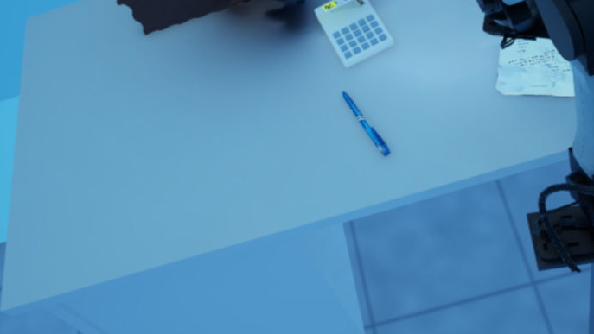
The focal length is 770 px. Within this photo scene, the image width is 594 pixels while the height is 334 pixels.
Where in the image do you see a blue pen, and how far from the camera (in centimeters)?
(376, 137), 117.6 centimeters

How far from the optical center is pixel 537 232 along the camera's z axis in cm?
97.3

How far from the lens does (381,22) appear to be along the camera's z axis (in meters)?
1.290

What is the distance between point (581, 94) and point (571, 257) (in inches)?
10.93

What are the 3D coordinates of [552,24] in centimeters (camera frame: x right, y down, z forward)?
(24.6, -13.7, 72.6)

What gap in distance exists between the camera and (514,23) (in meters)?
0.988

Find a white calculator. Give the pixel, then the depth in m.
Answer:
[350,43], 1.285 m

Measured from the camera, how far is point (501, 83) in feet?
3.838

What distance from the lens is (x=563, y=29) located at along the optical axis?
70.3 cm

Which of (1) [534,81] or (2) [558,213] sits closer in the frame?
(2) [558,213]

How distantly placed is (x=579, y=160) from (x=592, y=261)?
0.175 m

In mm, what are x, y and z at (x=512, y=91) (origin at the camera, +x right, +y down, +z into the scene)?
(329, -116, 1157)

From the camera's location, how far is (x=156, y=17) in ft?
4.721

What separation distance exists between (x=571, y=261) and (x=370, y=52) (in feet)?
1.614

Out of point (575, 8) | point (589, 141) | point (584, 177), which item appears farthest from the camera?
point (584, 177)

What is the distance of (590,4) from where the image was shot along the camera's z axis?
68.9 cm

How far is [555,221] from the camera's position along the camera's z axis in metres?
1.011

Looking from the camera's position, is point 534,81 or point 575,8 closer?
point 575,8

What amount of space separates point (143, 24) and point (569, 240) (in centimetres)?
87.2
